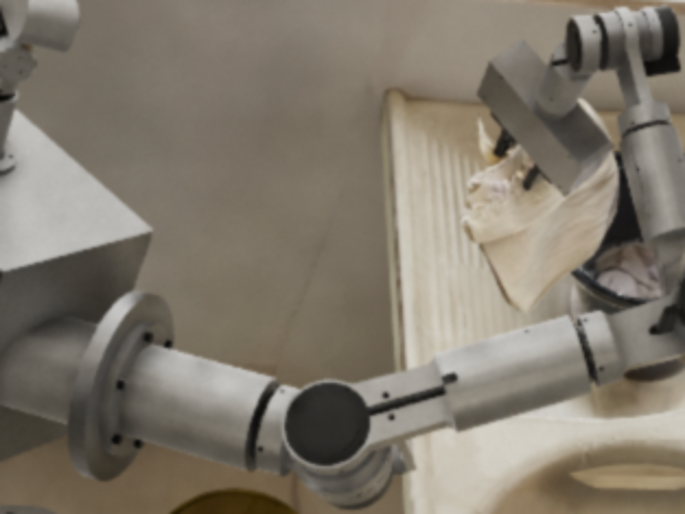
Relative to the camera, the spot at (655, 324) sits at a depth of 115 centimeters.
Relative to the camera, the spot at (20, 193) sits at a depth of 127 centimeters.
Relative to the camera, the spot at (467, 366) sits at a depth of 113 centimeters.
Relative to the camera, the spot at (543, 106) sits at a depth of 138 centimeters.
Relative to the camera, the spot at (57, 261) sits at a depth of 122 centimeters.
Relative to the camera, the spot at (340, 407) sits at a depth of 116 centimeters.
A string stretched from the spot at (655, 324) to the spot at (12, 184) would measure 56 centimeters.
